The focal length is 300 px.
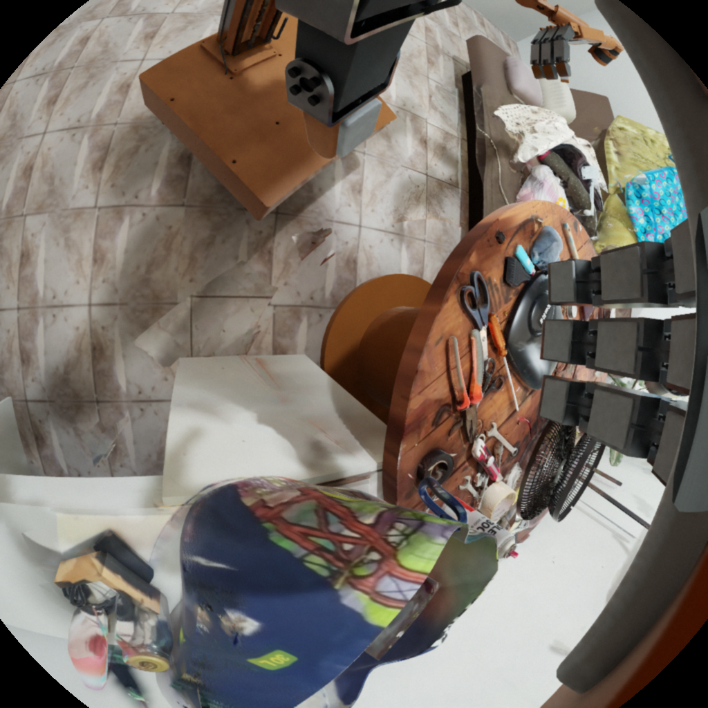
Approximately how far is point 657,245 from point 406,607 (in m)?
0.476

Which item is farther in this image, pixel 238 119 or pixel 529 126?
pixel 529 126

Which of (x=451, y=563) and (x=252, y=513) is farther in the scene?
(x=451, y=563)

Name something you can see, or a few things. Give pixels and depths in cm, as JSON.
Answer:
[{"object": "dark blanket", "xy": [562, 150], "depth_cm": 91.2}, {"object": "blue cloth", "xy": [543, 251], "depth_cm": 49.6}, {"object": "white blanket", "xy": [540, 134], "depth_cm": 95.5}]

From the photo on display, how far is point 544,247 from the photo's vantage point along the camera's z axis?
495 mm

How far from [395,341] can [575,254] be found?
2.072 ft

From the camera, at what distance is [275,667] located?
6.84 inches

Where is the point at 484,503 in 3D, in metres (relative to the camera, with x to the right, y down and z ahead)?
(0.280, 0.322, 0.559)

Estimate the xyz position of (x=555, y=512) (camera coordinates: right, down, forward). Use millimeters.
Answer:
(561, 442, 638)

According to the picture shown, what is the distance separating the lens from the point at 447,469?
48.1cm

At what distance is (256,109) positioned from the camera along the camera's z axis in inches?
24.52

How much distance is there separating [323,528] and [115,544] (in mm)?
352

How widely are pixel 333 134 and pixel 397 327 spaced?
97.3 centimetres

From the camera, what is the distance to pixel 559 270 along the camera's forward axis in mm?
164

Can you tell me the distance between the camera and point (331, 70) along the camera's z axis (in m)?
0.061

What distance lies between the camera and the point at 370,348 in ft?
3.717

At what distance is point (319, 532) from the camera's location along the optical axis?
0.889ft
